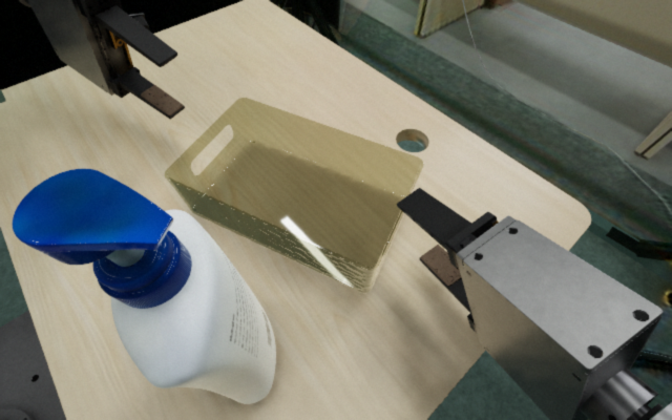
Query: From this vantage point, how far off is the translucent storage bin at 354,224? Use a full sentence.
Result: Along the camera's viewing axis, the translucent storage bin at 354,224 is 407 mm out.
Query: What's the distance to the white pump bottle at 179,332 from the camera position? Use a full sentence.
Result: In this image, the depth of the white pump bottle at 179,332 is roughly 151 mm.
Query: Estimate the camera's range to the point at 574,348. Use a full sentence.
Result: The point at 574,348 has a depth from the camera of 144 mm.
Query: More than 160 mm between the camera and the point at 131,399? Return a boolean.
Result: True
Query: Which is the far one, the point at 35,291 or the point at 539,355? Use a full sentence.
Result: Of the point at 35,291 and the point at 539,355, the more remote from the camera is the point at 35,291.
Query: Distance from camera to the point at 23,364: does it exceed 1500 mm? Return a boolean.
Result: False
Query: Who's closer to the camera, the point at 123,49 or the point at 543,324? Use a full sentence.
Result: Of the point at 123,49 and the point at 543,324, the one in front from the camera's view is the point at 543,324.
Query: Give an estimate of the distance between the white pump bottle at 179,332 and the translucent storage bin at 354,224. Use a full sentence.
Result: The estimated distance from the translucent storage bin at 354,224 to the white pump bottle at 179,332 is 277 mm.
